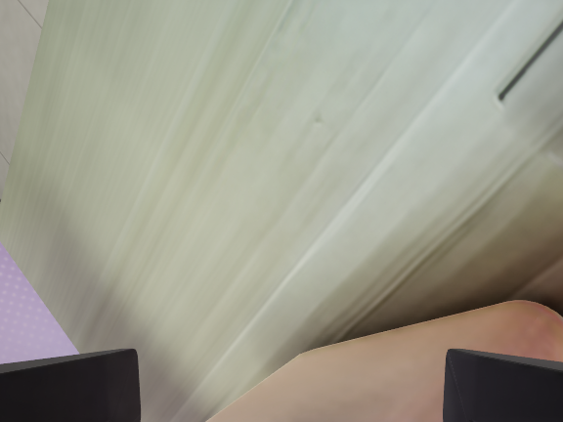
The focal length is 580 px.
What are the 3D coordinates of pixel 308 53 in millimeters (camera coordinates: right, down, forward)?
(14, -83, 304)

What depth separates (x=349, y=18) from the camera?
0.928 ft

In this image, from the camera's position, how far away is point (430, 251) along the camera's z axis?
291 mm

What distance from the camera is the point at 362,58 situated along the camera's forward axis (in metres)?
0.28

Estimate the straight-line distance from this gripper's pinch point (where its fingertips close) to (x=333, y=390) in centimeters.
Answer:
15.4

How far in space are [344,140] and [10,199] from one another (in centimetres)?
39.5

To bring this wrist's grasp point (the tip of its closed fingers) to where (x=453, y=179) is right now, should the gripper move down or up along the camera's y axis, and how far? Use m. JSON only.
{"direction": "up", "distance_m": 0.045}

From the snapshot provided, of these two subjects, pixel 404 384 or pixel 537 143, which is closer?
pixel 404 384

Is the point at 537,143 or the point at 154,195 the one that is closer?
the point at 537,143

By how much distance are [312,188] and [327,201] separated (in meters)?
0.01

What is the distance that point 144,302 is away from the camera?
1.541 feet

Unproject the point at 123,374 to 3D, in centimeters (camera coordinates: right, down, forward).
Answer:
(-2.5, 2.6, 9.2)

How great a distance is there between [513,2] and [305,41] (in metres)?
0.11

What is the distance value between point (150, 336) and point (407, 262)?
259 millimetres

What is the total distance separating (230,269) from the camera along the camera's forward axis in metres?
0.39

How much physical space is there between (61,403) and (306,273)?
0.929 ft

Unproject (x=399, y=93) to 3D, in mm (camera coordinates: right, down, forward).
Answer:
(57, -57, 278)

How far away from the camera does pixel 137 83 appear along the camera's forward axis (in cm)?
39.8

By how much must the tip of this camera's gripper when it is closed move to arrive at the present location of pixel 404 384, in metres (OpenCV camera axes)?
(0.043, 0.034, 0.112)

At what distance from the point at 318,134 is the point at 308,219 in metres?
0.05

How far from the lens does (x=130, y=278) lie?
1.550 feet

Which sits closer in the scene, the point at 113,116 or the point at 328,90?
the point at 328,90

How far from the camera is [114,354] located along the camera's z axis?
0.287 ft

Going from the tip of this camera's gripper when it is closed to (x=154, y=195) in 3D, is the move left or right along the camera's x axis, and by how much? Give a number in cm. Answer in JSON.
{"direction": "left", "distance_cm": 9.3}

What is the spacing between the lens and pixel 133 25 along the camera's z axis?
0.38 metres

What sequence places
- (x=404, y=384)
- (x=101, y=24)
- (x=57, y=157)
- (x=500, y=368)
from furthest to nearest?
1. (x=57, y=157)
2. (x=101, y=24)
3. (x=404, y=384)
4. (x=500, y=368)

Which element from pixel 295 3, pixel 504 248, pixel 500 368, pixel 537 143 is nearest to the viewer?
pixel 500 368
